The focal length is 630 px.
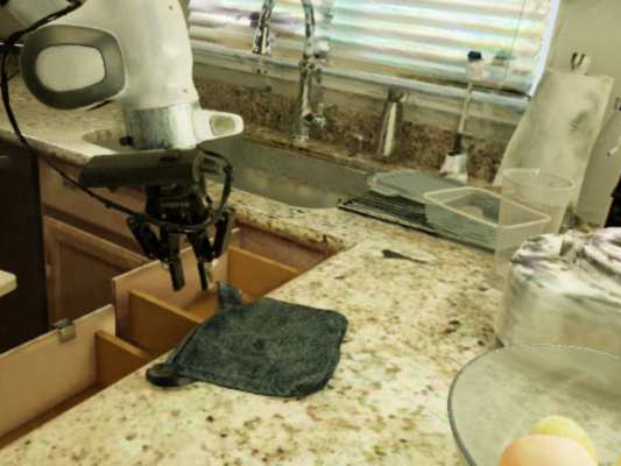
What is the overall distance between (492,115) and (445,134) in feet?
0.41

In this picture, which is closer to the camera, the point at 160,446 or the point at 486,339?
the point at 160,446

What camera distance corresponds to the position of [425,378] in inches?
29.57

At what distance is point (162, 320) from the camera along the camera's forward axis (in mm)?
1019

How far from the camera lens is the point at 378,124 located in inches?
67.39

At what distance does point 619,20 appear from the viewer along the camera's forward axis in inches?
53.52

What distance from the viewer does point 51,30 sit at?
0.64m

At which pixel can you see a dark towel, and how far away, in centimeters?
(223, 357), 73.0 centimeters

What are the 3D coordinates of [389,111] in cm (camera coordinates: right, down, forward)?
(20.3, -31.2, 160.5)

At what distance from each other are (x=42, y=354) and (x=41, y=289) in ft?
3.27

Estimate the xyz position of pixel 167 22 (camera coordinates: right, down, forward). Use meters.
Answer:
(-0.150, -0.220, 0.656)

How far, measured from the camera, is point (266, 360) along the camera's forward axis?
0.74 metres

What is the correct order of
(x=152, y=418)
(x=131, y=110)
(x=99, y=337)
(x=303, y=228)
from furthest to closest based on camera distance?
(x=303, y=228) > (x=99, y=337) > (x=131, y=110) > (x=152, y=418)

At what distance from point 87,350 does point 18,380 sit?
0.369 feet

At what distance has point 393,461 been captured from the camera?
0.61 meters

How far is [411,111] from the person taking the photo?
65.81 inches

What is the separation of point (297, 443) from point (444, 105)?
1.18 m

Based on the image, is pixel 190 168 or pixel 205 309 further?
pixel 205 309

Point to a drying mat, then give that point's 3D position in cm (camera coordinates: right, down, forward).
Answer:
[400, 211], at (18.1, -4.3, 126.3)
